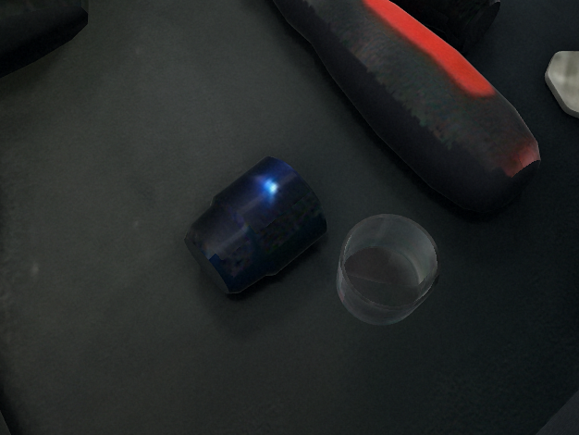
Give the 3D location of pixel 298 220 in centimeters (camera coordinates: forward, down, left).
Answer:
(13.9, 0.1, -0.2)

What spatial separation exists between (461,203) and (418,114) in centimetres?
2.4

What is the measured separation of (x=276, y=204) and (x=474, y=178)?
1.79 inches

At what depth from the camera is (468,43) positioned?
178 millimetres

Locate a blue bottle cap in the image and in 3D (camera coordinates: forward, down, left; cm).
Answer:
(286, 213), at (13.8, -0.1, 0.1)

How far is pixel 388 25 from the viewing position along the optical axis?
0.507ft

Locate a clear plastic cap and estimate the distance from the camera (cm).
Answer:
[387,291], 15.3 cm

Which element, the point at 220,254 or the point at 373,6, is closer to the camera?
the point at 220,254

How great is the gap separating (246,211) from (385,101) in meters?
0.045

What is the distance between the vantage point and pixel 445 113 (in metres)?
0.144

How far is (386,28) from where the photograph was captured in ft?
0.506

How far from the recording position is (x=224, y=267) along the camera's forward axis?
5.33 inches

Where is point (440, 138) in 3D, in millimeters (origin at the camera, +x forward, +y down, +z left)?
(145, -18, -35)

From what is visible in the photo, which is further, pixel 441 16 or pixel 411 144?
pixel 441 16

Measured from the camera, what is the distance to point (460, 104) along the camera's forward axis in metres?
0.144

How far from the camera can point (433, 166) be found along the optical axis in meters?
0.148

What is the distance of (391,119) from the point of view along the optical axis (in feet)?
0.500

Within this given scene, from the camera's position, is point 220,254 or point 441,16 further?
point 441,16

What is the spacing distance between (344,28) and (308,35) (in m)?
0.015
